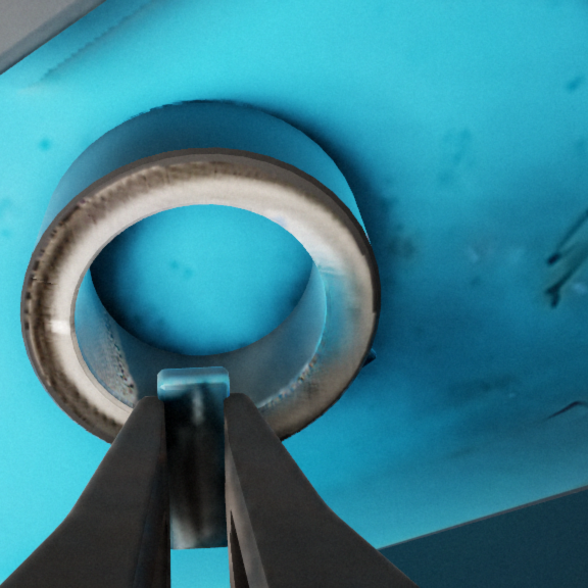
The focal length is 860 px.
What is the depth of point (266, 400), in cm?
13.0
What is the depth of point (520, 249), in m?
0.14
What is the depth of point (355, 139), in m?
0.13
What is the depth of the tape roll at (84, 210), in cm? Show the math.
True size ≈ 4.8 cm
Edges: (24, 276), (378, 269)
Apparent size = √((378 - 24)² + (276 - 269)²) = 354 px
Depth = focal length × true size / apparent size = 860 × 4.8 / 354 = 11.7 cm
